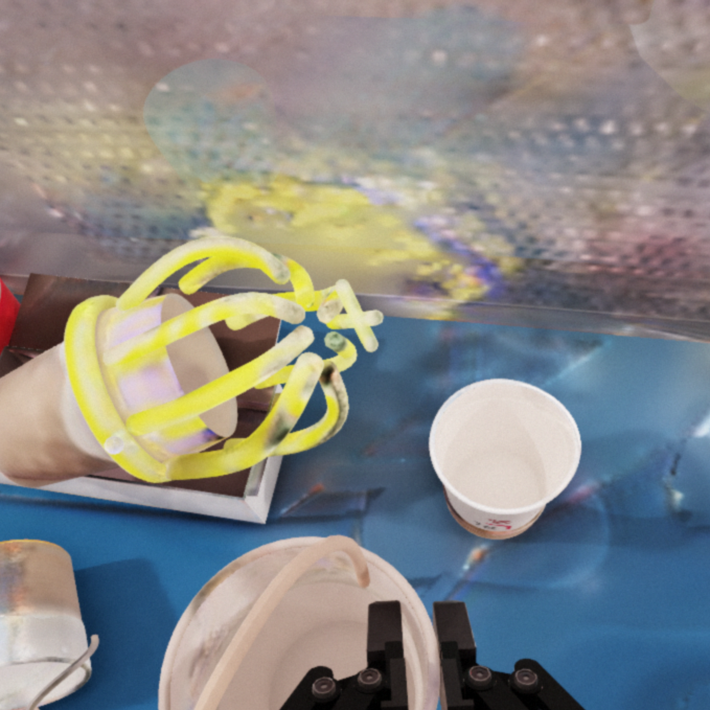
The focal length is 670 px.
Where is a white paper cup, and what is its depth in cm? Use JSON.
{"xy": [513, 445], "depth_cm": 37.5}
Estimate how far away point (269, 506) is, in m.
0.384
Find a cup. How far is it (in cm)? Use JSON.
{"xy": [177, 398], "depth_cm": 29.2}
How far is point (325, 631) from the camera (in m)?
0.224
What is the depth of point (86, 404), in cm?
28.7
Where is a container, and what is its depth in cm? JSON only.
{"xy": [17, 614], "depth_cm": 30.8}
